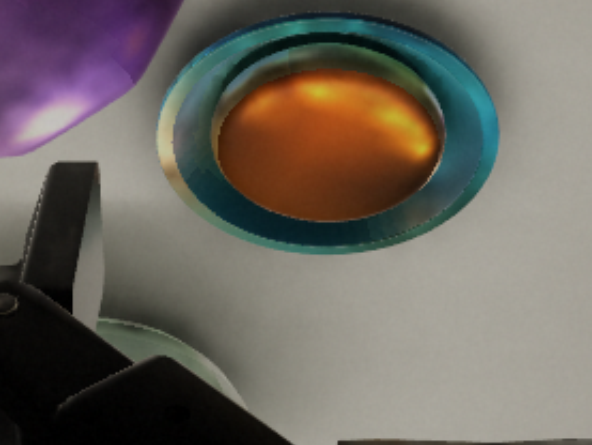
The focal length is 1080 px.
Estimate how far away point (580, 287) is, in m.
0.383
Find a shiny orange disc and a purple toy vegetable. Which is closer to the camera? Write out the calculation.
Shiny orange disc: pixel (377, 142), depth ≈ 31.1 cm
Purple toy vegetable: pixel (24, 45), depth ≈ 23.9 cm
Comparison: 23.9 < 31.1
Answer: purple toy vegetable
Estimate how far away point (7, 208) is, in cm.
36.3
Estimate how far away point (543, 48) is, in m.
0.312
